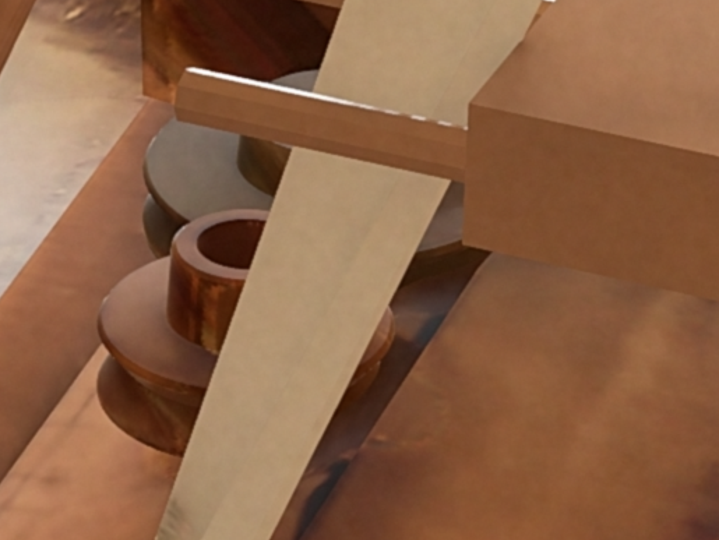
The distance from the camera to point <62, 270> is 2.29m.
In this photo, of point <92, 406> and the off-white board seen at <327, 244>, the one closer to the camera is the off-white board seen at <327, 244>.
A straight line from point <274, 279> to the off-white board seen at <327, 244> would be 0.03m long.
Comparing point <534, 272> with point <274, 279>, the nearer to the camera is point <274, 279>.
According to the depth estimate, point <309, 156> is 1.66m from the camera.
